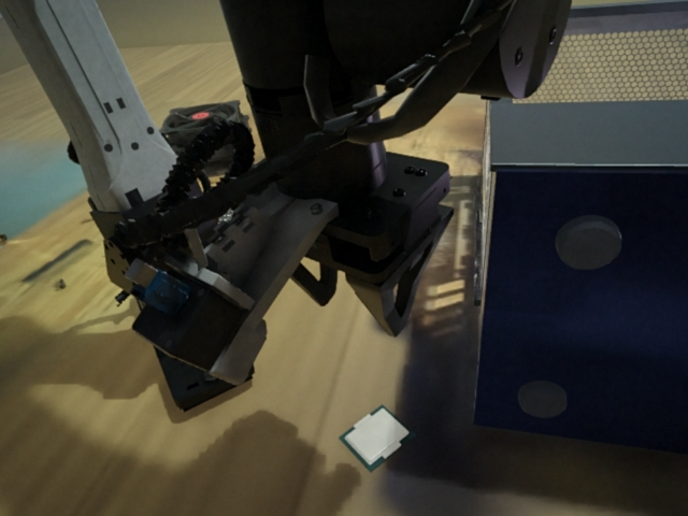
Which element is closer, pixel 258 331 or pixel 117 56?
pixel 258 331

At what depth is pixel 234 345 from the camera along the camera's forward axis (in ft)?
0.661

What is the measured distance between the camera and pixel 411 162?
240 millimetres

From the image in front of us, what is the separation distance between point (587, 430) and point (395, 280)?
21.9cm

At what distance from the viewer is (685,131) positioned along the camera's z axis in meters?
0.256

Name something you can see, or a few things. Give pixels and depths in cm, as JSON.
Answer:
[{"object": "computer case", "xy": [664, 282], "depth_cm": 26.1}]

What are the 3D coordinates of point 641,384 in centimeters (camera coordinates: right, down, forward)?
(18.7, 7.9, 30.7)

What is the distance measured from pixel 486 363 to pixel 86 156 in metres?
0.317

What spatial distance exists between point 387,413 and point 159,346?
239mm

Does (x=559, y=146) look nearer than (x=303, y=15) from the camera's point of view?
No

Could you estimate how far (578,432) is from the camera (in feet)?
1.137

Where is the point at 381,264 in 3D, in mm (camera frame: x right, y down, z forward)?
(16, 3, 216)

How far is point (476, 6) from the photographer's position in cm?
11.8

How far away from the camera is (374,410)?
387 millimetres

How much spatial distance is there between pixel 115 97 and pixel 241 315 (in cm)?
22.2

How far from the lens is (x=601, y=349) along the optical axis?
11.74 inches

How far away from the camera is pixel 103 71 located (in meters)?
0.327

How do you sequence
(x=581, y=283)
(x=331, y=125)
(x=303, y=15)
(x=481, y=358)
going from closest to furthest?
(x=331, y=125) → (x=303, y=15) → (x=581, y=283) → (x=481, y=358)
